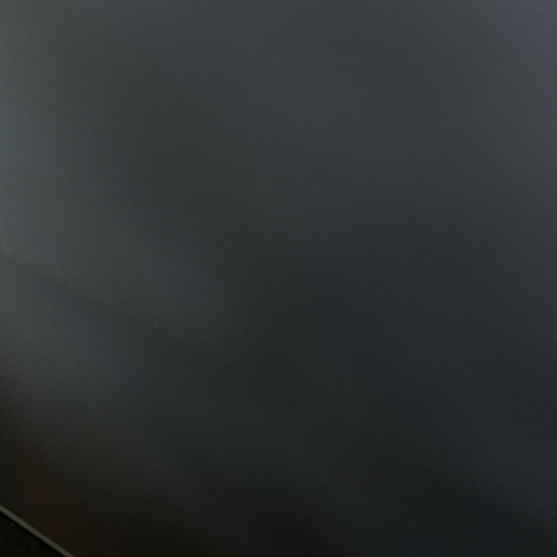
Depth to the surface at (173, 490), please.
1) 60 cm
2) 119 cm
Answer: 2
Depth to the surface at (165, 450), please.
1) 55 cm
2) 115 cm
3) 242 cm
Answer: 2
Depth to the surface at (397, 490), please.
1) 181 cm
2) 605 cm
3) 99 cm
4) 331 cm
Answer: 3
Depth to the surface at (25, 310), please.
1) 112 cm
2) 59 cm
Answer: 1
Depth to the surface at (354, 512), please.
1) 187 cm
2) 33 cm
3) 105 cm
4) 59 cm
Answer: 3
Depth to the surface at (195, 447), please.
1) 318 cm
2) 112 cm
3) 188 cm
Answer: 2
Report the depth value at the surface at (450, 535).
1) 44 cm
2) 100 cm
3) 66 cm
Answer: 2
